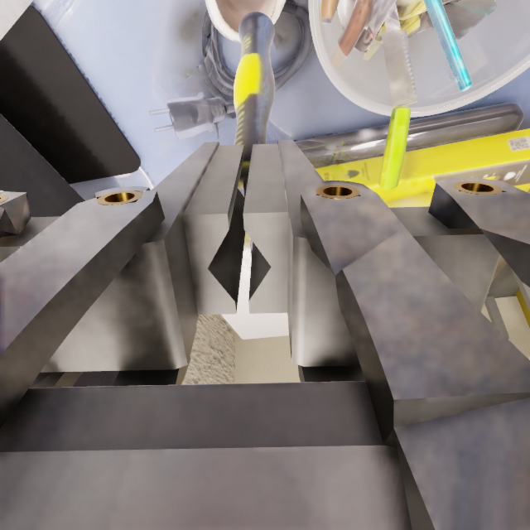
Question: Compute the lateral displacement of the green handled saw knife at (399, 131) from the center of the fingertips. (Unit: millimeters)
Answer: 97 right

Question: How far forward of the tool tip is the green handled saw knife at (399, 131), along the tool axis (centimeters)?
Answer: 14.7

